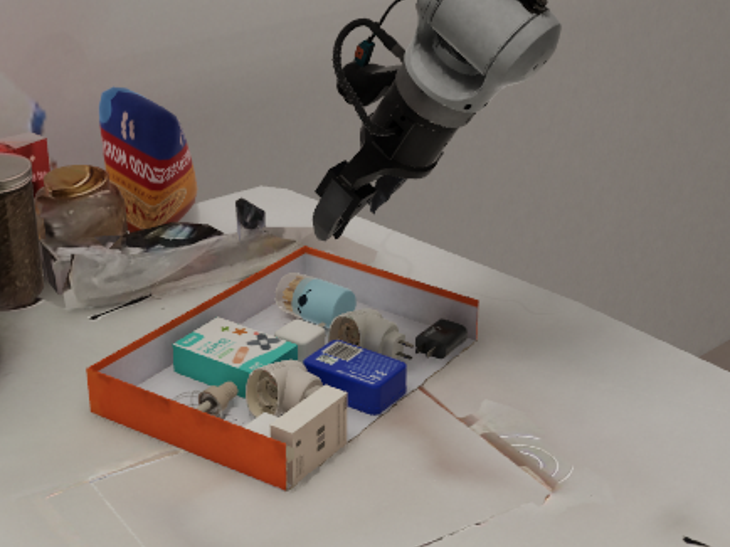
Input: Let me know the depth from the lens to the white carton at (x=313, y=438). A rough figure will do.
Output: 1.1 m
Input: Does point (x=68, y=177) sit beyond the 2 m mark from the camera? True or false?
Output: false
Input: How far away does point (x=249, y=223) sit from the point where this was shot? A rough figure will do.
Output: 1.5 m
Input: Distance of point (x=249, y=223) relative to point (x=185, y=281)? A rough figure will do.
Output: 0.1 m
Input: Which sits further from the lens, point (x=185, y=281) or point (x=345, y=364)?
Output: point (x=185, y=281)
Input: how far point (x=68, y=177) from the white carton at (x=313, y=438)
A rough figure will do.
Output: 0.5 m
